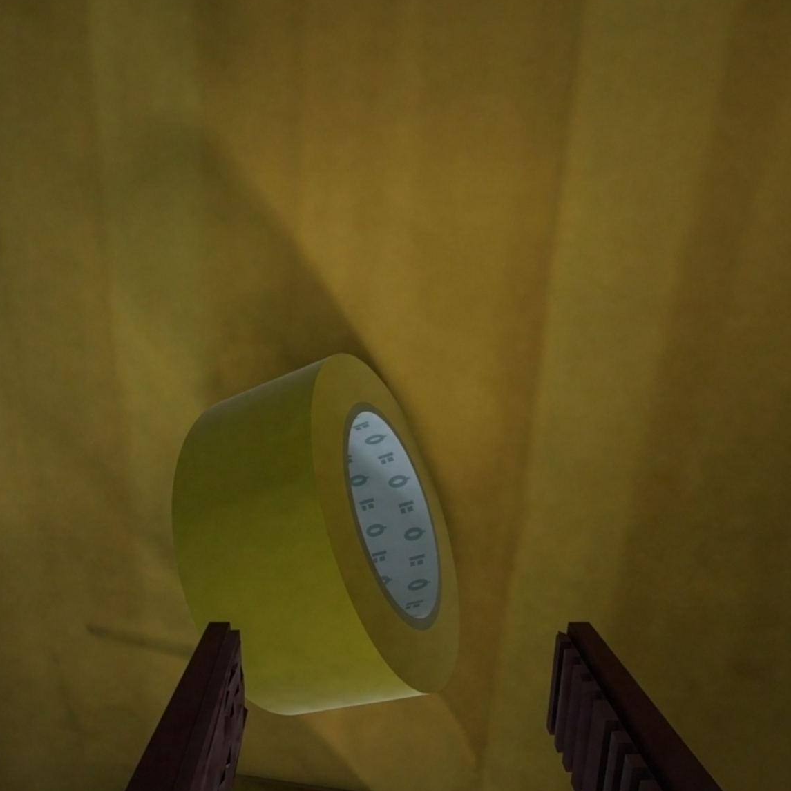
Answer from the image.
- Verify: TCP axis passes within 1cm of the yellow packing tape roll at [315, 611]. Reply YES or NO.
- NO
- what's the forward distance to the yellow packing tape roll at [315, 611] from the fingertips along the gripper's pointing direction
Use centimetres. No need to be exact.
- 5cm
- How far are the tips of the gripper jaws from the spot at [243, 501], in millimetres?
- 74mm
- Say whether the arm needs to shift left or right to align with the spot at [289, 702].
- left
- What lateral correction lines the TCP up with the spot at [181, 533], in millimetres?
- left: 60mm
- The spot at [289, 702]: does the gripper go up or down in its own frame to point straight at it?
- down
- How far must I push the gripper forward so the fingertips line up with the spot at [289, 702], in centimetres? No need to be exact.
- 6cm
